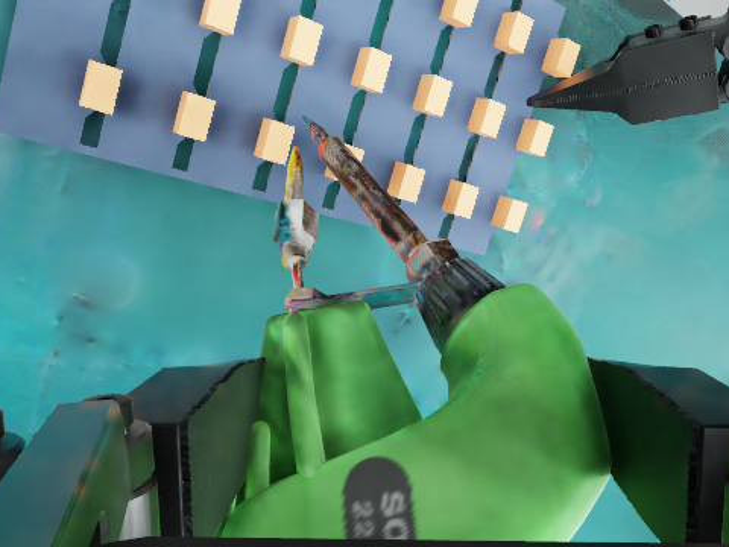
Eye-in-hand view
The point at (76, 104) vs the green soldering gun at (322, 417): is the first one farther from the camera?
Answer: yes
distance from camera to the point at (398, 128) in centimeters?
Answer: roughly 21 centimetres
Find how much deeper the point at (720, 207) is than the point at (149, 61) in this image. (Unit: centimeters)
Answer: roughly 13 centimetres
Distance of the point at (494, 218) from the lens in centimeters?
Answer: roughly 24 centimetres
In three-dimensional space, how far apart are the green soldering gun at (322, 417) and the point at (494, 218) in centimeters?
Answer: roughly 14 centimetres
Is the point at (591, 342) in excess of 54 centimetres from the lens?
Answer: no
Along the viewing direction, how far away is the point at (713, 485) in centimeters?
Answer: roughly 8 centimetres
